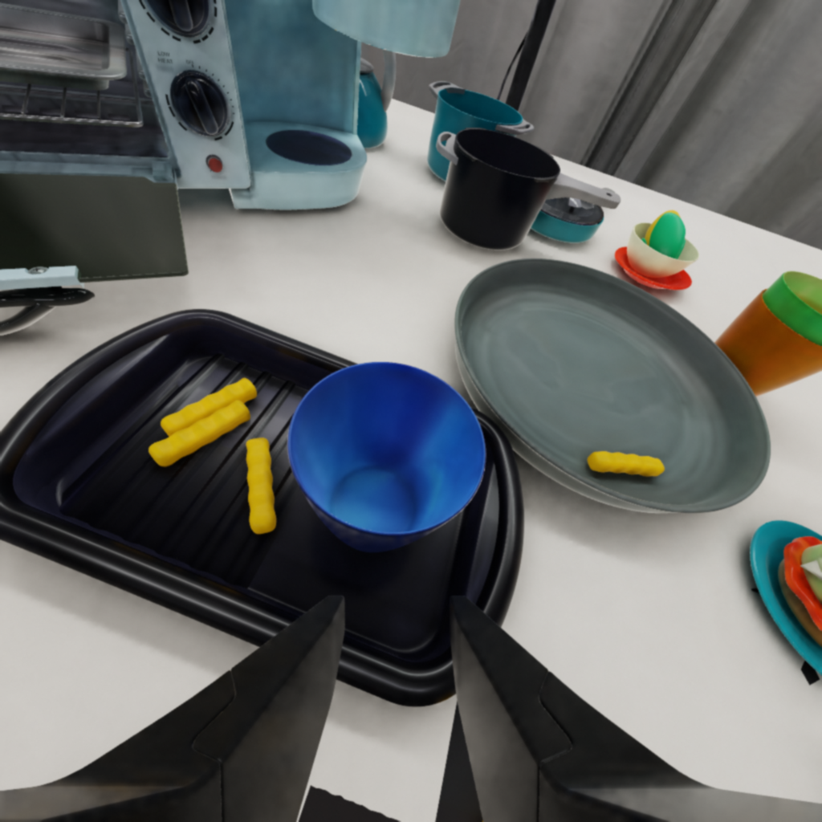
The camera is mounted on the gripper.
Aligning with the grey round pan near x=567, y=347. Lateral correction? Vertical correction? Use mm.
147 right / 101 up

how far is the orange cup near x=766, y=341 in front of gripper along the direction its pointing
Use mm. Just the number.
188

Does the yellow fry near x=169, y=424 appear on the right-hand side relative to the gripper? Write 1 for yes and 0 for no.
0

